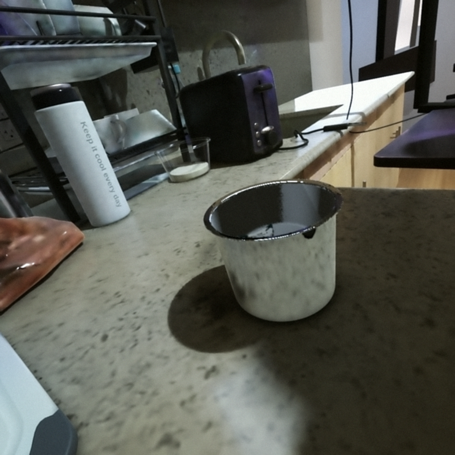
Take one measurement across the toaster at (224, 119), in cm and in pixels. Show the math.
Actual size ≈ 24.9 cm
Opposite edges: (187, 129), (278, 106)
Size in pixels = √((278 - 187)² + (129 - 106)²) = 94 px
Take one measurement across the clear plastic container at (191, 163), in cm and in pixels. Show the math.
Actual size ≈ 10.7 cm
Opposite edges: (163, 166), (209, 154)
Size in pixels = √((209 - 163)² + (166 - 154)²) = 48 px
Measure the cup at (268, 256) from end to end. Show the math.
Actual size ≈ 12.0 cm
Opposite edges: (262, 318), (276, 180)
Size in pixels = √((276 - 262)² + (318 - 180)²) = 139 px
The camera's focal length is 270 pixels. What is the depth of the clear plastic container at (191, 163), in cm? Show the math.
Depth = focal length × actual size / size in pixels = 270 × 10.7 / 48 = 60.2 cm
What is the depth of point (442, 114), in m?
0.656
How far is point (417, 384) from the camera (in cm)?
14.6
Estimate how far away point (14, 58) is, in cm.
42.0
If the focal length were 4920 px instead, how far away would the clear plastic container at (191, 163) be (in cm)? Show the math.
Depth = focal length × actual size / size in pixels = 4920 × 10.7 / 48 = 1096.8 cm
